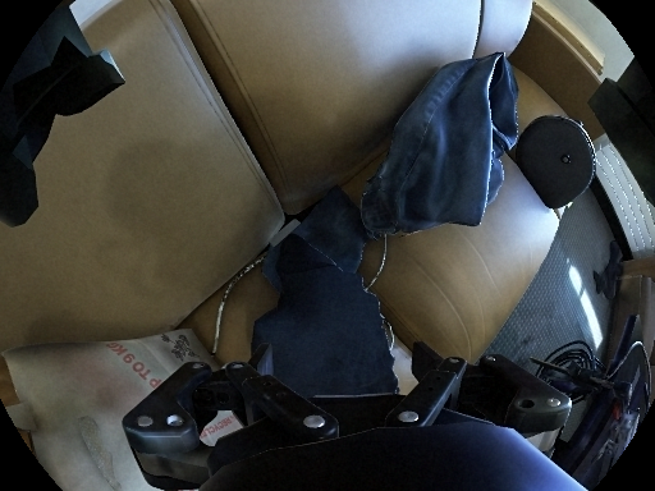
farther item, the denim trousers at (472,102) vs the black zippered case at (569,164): The black zippered case.
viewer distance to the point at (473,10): 27.9 centimeters.
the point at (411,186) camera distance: 32.8 centimeters.
